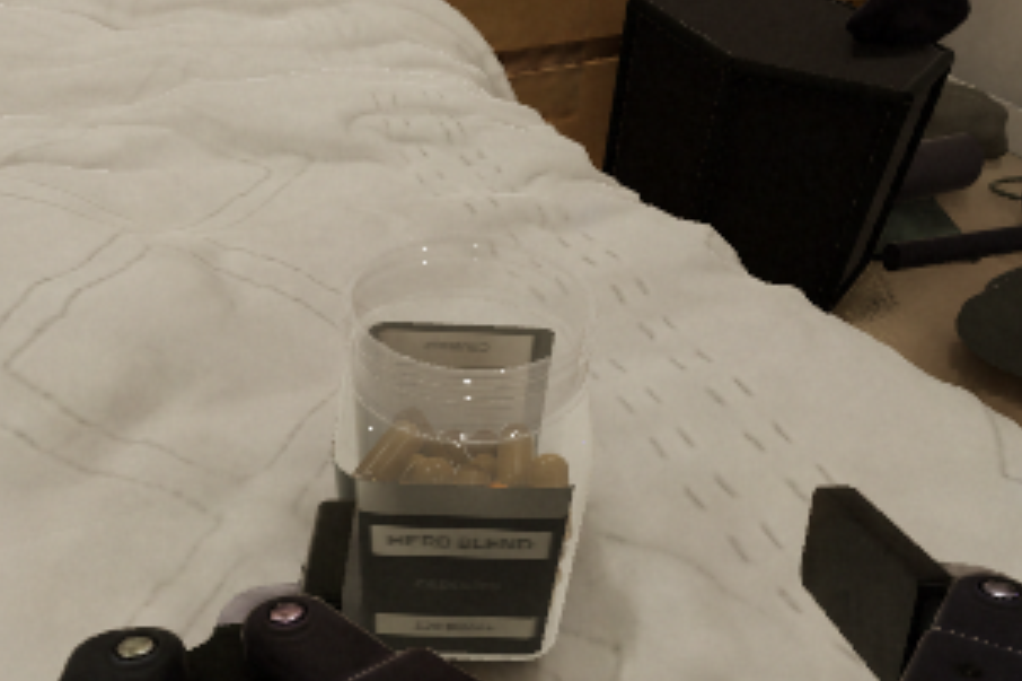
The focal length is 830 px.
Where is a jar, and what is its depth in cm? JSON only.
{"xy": [482, 472], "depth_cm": 19.8}
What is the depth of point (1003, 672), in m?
0.093
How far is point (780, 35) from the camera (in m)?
1.428
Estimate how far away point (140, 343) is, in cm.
31.2
